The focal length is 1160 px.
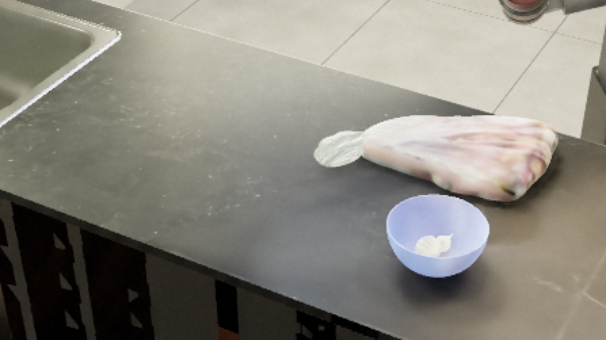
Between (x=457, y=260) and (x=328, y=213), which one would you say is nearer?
(x=457, y=260)

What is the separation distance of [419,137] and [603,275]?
400 millimetres

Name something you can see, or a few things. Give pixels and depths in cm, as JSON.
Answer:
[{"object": "blue plastic bowl", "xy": [403, 220], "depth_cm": 177.1}]

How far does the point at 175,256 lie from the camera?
5.811 feet

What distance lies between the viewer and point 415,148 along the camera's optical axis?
1.926 metres

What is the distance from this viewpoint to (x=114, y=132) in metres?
2.040

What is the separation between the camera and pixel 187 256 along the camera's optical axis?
1.765 metres

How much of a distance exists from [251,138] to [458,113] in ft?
1.239

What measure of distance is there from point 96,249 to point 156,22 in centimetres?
47.3

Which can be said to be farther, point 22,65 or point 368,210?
point 22,65

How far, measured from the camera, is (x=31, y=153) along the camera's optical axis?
6.517 feet

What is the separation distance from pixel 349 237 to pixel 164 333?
349 mm

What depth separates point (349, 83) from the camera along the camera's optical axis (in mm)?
2170

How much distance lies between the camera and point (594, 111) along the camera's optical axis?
2.250 metres

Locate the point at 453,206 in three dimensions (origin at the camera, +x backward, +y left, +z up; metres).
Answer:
(-1.775, -0.230, -0.056)

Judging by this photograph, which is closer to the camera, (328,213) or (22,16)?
(328,213)

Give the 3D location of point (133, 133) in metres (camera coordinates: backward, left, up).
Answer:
(-2.036, 0.296, 0.064)

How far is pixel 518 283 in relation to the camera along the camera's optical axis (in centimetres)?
171.3
